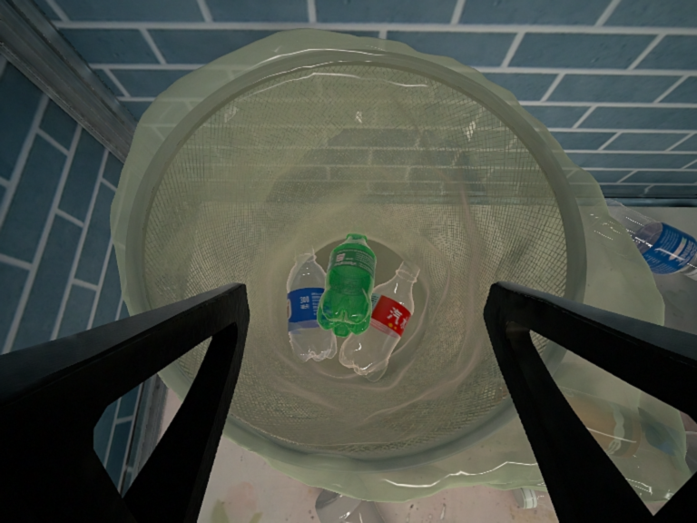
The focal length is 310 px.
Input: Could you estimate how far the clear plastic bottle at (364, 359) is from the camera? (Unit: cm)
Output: about 35.9 cm
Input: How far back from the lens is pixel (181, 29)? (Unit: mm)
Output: about 281 mm
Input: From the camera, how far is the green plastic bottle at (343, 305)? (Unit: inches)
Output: about 13.6 in
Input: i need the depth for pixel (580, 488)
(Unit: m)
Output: about 0.067 m
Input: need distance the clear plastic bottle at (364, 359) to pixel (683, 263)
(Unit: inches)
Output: about 17.3 in
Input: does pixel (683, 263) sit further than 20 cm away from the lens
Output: yes
